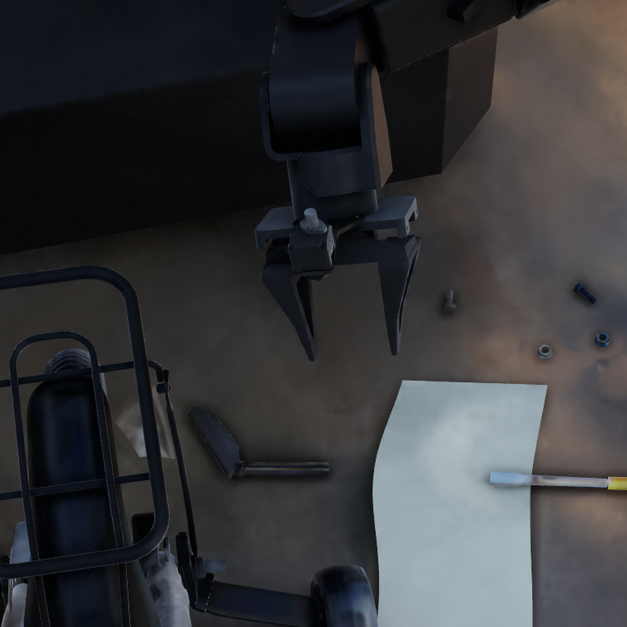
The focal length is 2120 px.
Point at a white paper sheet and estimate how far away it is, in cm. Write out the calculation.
Location: (479, 559)
Opposite edges: (377, 550), (531, 558)
Apparent size = √((531 - 377)² + (558 - 550)²) = 154 px
Real size ≈ 12.8 cm
Distance from the camera = focal length × real size / apparent size = 2120 × 12.8 / 154 = 176.2 cm
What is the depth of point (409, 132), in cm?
183.9
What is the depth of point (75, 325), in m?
1.886
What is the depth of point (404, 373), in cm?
185.9
